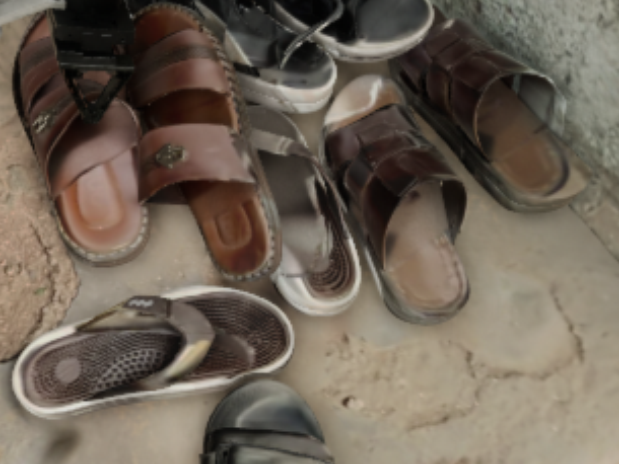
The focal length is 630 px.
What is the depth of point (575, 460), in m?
0.64
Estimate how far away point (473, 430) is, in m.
0.64
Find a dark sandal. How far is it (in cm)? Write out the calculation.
Position in the image: (433, 71)
Opposite edges: (422, 38), (578, 194)
Size in the image = √((578 − 422)² + (194 − 38)²) = 221 px
Real size ≈ 23.9 cm
Depth = focal length × real size / size in the image = 630 × 23.9 / 221 = 68.1 cm
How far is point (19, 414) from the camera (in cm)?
60.0
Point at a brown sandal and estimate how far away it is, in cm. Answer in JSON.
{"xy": [203, 130], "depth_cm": 58.0}
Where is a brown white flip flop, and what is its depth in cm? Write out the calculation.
Position in the image: (106, 375)
Opposite edges: (12, 372), (289, 323)
Size in the image = √((289 − 12)² + (372 − 323)²) = 281 px
Real size ≈ 26.5 cm
Depth = focal length × real size / size in the image = 630 × 26.5 / 281 = 59.4 cm
